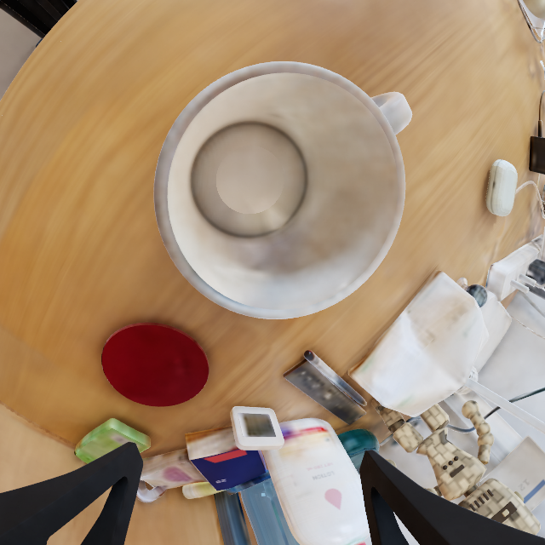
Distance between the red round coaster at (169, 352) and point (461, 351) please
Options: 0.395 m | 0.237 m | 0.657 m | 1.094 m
0.237 m
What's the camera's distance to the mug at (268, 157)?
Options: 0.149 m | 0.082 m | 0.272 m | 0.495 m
0.149 m
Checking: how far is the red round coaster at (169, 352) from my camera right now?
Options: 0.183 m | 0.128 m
0.183 m
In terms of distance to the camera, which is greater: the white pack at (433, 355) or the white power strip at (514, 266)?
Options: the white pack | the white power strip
the white power strip
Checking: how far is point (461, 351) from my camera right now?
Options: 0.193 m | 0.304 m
0.193 m
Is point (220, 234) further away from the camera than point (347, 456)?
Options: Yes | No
No
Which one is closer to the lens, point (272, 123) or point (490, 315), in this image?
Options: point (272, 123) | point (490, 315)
point (272, 123)
